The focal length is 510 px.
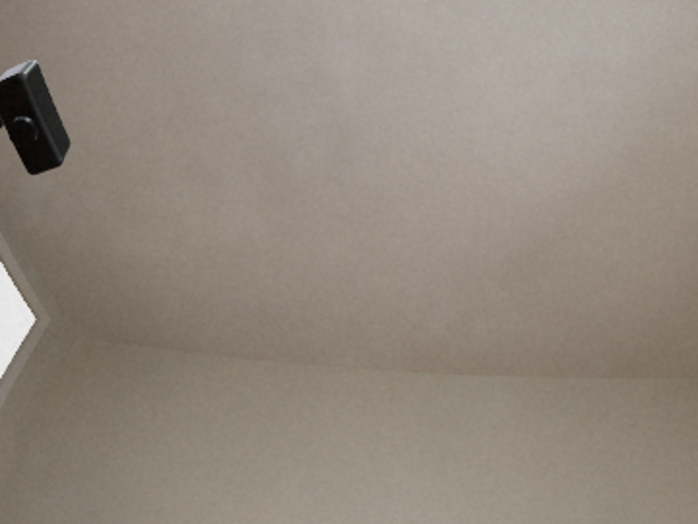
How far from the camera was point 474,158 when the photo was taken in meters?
1.554

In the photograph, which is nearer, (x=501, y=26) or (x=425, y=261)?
(x=501, y=26)

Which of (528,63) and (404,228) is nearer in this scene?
(528,63)

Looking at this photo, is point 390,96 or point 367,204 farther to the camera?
point 367,204

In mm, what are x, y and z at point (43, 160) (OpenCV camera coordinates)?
(-202, -65, 289)

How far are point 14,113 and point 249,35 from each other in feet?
4.252

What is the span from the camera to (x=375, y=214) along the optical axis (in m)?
1.776

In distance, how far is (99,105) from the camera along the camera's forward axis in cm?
166.3

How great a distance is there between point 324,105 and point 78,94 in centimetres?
95.1

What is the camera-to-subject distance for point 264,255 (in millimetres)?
2004

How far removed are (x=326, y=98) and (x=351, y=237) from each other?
55.1 centimetres

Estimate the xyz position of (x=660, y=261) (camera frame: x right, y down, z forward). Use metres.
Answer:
(1.171, -0.007, 1.665)

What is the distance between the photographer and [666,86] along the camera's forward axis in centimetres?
123.9

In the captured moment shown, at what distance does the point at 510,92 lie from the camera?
1381 millimetres

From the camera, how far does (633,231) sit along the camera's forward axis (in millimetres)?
1608

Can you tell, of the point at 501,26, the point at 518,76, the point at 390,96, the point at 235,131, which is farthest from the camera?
the point at 235,131

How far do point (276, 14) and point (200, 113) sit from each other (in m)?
0.443

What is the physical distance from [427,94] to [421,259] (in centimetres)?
65.5

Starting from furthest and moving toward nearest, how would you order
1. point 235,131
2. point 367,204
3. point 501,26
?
point 367,204
point 235,131
point 501,26

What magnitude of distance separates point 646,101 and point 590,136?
0.700ft

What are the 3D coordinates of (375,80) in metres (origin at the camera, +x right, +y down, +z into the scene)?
(0.065, -0.537, 1.445)

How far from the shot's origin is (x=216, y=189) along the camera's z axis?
5.991ft

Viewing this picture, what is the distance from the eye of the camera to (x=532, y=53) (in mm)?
1287
